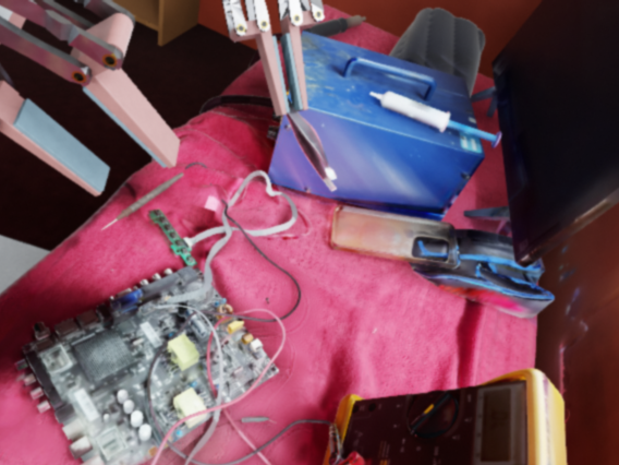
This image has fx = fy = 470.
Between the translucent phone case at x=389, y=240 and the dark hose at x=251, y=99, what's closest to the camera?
the translucent phone case
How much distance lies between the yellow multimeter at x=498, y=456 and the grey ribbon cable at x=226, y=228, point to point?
14.5 inches
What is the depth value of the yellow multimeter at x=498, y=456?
12.1 inches
